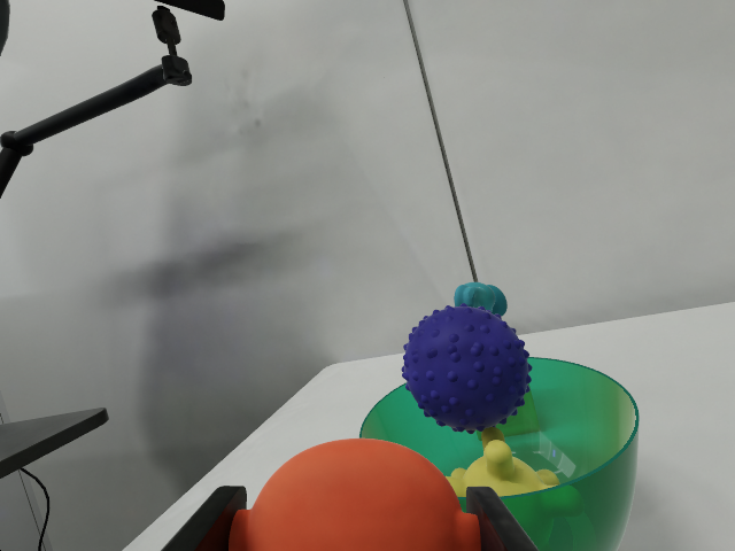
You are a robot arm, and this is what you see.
the spot at pixel [727, 250] depth value: 47 cm.
the spot at pixel [210, 365] depth (from camera): 79 cm.
the purple round toy at [454, 343] or the spot at pixel [389, 465] farther away: The purple round toy at [454, 343].
the spot at pixel [217, 225] depth value: 73 cm.
range to the spot at pixel [285, 96]: 64 cm.
nearest pick (the spot at pixel [318, 545], the spot at pixel [501, 149]): The spot at pixel [318, 545].
direct distance the spot at pixel [210, 365]–the purple round toy at [454, 343]: 73 cm.
